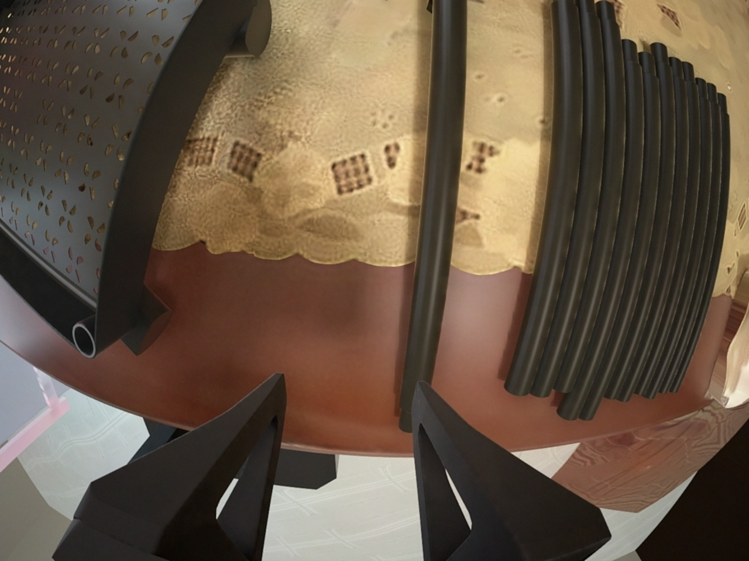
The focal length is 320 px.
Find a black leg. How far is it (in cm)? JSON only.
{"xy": [429, 270], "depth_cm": 14.4}
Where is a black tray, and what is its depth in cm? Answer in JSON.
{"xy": [141, 310], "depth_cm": 14.1}
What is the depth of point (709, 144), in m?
0.124
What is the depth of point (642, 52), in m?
0.116
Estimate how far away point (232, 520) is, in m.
0.070
